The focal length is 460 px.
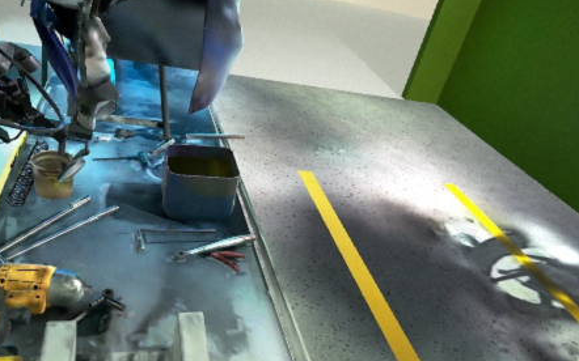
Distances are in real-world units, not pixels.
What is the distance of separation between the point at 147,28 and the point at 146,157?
1.135 ft

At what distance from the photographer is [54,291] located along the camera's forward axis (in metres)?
0.713

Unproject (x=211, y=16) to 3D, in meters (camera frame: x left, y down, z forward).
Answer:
(0.155, -0.316, 0.894)

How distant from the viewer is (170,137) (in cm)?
138.6

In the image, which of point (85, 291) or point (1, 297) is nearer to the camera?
point (1, 297)

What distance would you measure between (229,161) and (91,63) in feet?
1.710

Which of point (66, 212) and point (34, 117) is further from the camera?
point (66, 212)

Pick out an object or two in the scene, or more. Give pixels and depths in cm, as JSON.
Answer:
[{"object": "silver metal rod", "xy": [8, 259], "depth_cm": 80.6}, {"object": "long silver rod", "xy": [41, 226], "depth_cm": 89.7}]

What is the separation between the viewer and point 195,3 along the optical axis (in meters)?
1.031

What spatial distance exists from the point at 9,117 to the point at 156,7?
47.2cm

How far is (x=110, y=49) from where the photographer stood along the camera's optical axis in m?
1.032

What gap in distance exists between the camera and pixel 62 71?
0.878 m

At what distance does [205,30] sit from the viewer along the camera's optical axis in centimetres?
88.9

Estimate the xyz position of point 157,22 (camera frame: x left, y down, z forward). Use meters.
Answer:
(0.300, -0.352, 1.030)

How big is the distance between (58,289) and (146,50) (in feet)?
1.923

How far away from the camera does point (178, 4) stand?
1023mm

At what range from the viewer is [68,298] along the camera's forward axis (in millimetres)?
724
